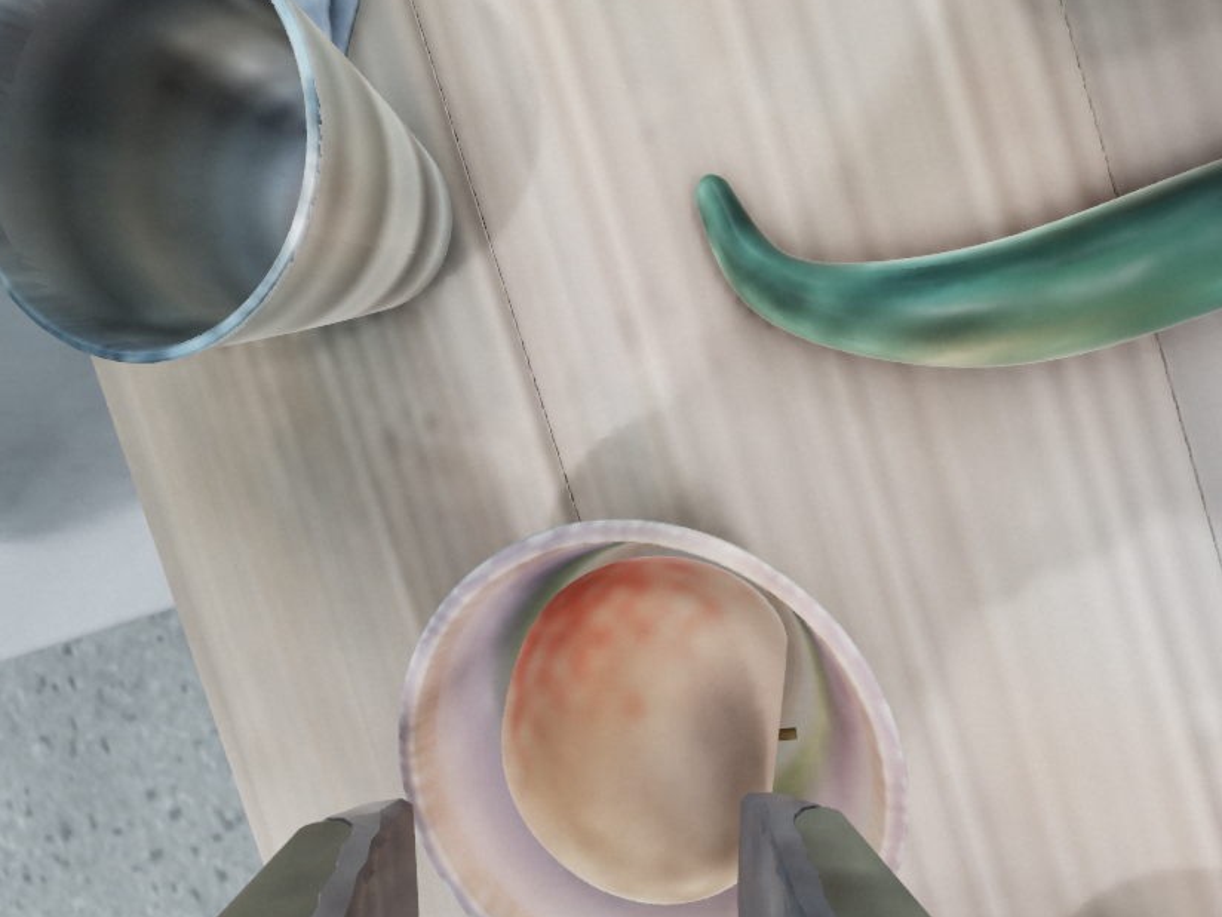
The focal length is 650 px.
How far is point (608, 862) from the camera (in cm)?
11.4
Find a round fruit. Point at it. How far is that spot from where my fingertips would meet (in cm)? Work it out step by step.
Where the fingertips would meet: at (594, 849), depth ≈ 10.4 cm
Round fruit: at (613, 757), depth ≈ 11.2 cm
Ahead = object depth − fingertip depth = 11.2 − 10.4 = 0.8 cm
Right of the fingertips ≈ 0.3 cm
Down from the fingertips ≈ -1.1 cm
Straight-line distance = √(ahead² + right² + down²) = √(0.8² + 0.3² + (-1.1)²) = 1.4 cm
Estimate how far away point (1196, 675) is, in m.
0.154
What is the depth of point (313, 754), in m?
0.209
